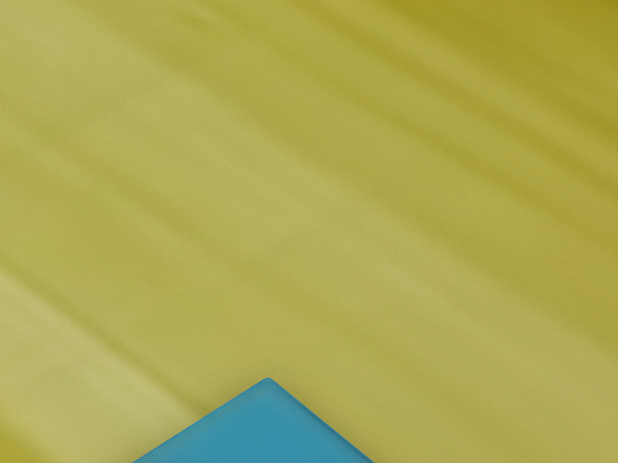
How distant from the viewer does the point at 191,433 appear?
366mm

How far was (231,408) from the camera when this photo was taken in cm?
37.0

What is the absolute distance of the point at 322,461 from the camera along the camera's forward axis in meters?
0.363

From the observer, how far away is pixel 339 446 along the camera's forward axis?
1.198ft

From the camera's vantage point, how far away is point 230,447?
0.364 m

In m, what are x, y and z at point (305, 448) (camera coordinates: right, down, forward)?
(-0.001, 0.033, 0.365)

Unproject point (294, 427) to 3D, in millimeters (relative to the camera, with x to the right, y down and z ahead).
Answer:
(-2, 30, 368)

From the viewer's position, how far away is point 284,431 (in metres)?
0.367

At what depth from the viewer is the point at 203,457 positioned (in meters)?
0.363

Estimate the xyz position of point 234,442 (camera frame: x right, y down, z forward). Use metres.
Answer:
(-0.011, 0.032, 0.365)

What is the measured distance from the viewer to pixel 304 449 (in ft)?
1.196

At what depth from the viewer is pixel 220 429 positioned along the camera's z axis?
1.204 feet
